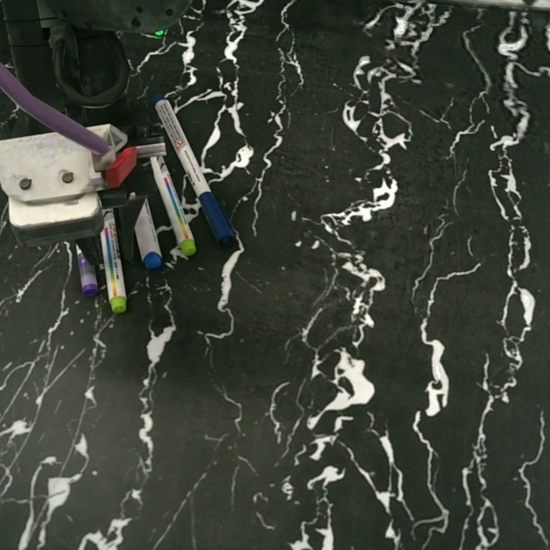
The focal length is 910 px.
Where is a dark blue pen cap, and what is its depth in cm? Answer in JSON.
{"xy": [211, 211], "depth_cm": 63.0}
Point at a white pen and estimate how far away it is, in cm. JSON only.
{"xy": [110, 237], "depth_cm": 61.9}
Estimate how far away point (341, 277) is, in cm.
61.6
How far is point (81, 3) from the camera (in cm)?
41.7
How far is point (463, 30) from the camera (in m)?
0.74
